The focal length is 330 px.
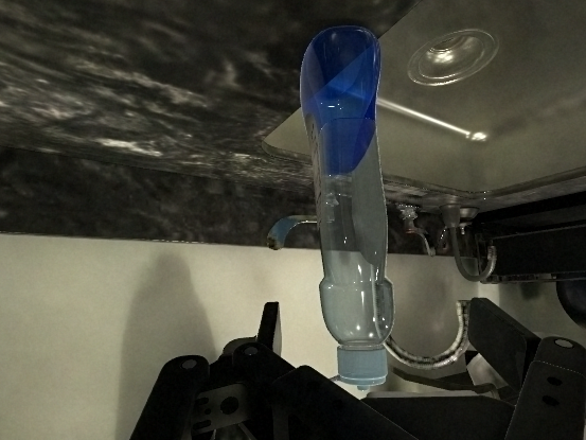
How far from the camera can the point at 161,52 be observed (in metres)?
0.249

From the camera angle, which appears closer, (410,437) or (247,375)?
(410,437)

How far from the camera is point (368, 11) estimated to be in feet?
0.716

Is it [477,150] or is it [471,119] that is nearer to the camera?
[471,119]

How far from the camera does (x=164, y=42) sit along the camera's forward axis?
0.240m

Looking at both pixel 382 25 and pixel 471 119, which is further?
pixel 471 119

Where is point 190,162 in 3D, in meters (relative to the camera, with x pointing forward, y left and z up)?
(0.452, 0.139, 0.077)

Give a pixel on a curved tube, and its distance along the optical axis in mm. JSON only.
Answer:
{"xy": [392, 348], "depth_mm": 537}

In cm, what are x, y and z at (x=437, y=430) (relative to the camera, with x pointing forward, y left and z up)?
(7.7, -3.3, -4.9)

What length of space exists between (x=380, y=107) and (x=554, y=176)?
333 millimetres

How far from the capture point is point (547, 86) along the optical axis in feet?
1.819

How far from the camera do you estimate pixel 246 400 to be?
0.103 m

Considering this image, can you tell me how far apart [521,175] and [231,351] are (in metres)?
0.708

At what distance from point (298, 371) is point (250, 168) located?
16.13 inches

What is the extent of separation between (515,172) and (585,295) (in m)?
0.279

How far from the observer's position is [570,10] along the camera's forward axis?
0.408m

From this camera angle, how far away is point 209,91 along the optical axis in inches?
11.71

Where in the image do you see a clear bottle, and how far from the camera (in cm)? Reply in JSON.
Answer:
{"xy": [349, 172], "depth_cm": 20.2}

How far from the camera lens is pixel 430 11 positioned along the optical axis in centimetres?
40.4
